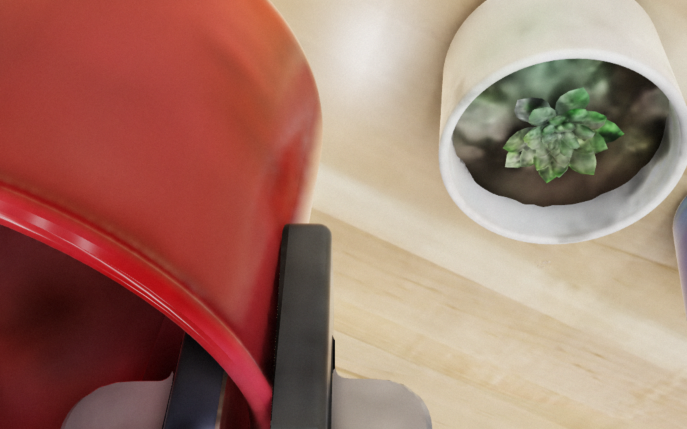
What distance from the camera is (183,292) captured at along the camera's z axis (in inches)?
2.82

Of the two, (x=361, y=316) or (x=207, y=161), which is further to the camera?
(x=361, y=316)

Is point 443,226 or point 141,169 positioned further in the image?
point 443,226

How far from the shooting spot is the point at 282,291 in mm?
94

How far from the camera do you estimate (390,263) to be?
1.163 ft

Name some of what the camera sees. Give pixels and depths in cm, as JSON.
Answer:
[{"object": "white plant pot", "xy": [578, 112], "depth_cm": 22.8}]

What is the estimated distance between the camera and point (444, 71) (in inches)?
10.35

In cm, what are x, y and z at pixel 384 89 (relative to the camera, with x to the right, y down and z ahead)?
(1.7, -5.1, 28.6)

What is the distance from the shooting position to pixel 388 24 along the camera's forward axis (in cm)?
26.6

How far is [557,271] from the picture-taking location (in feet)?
1.124

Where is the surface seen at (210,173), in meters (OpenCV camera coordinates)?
(-0.017, -0.005, 0.089)

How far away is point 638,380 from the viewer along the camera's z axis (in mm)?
391

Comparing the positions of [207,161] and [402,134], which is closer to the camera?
[207,161]

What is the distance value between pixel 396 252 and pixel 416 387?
116mm

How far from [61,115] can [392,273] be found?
0.950 feet

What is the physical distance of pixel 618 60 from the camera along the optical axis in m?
0.204

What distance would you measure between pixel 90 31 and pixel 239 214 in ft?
0.100

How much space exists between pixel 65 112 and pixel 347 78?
213mm
